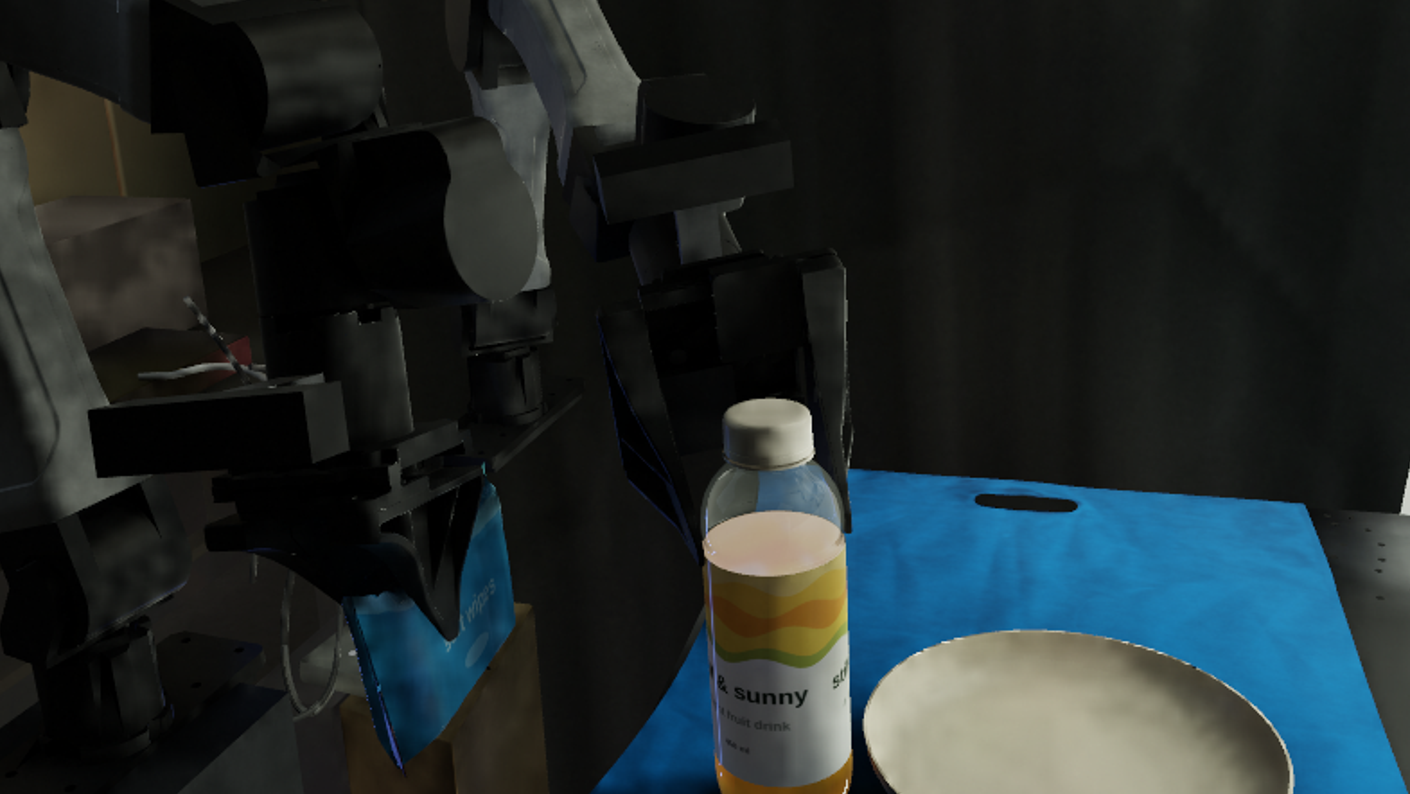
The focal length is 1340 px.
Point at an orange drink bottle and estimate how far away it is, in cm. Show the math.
Position in the image: (758, 670)
Edges: (708, 648), (847, 642)
Span in pixels = sqrt((847 - 708)^2 + (648 - 642)^2) = 139 px
True span ≈ 6.4 cm
Depth = focal length * true span / span in pixels = 1340 * 6.4 / 139 = 61.7 cm
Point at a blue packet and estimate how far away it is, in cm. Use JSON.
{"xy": [426, 676], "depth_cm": 58.1}
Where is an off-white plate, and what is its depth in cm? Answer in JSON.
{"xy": [1121, 719], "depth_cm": 70.4}
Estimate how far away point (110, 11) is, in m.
0.544
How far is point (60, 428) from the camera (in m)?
0.670
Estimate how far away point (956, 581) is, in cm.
85.9
